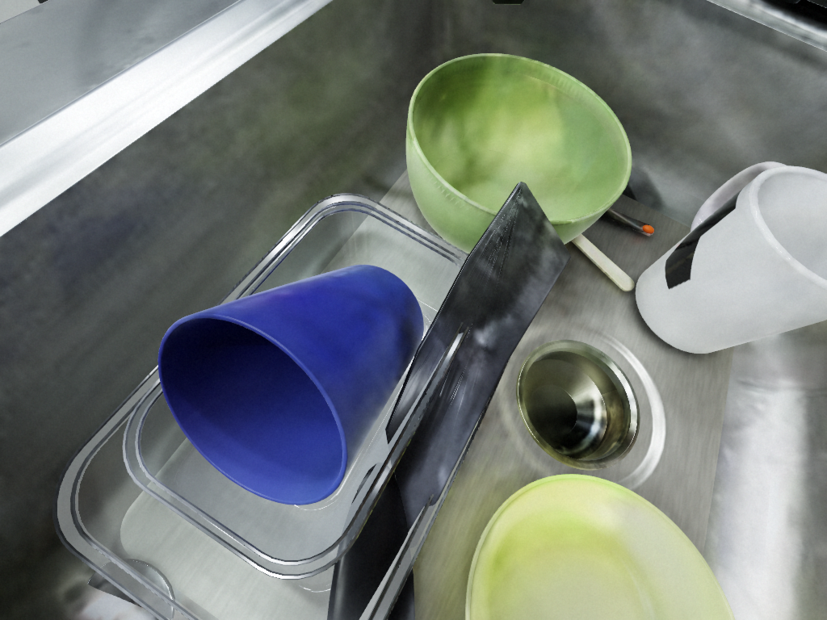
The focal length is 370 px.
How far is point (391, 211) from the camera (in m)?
0.227
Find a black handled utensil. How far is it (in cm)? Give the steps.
Pixel: (512, 278)
Endpoints: (328, 604), (543, 212)
Span in pixels = sqrt((543 - 328)^2 + (604 - 212)^2) = 447 px
Real span ≈ 20.5 cm
Distance from the camera = focal length * real span / span in pixels = 370 * 20.5 / 447 = 17.0 cm
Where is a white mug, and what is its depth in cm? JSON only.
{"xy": [729, 268], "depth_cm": 21.1}
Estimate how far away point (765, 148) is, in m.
0.287
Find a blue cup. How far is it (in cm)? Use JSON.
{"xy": [271, 356], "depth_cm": 18.1}
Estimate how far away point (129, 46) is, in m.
0.157
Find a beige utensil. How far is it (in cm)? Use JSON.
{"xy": [620, 276], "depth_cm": 29.6}
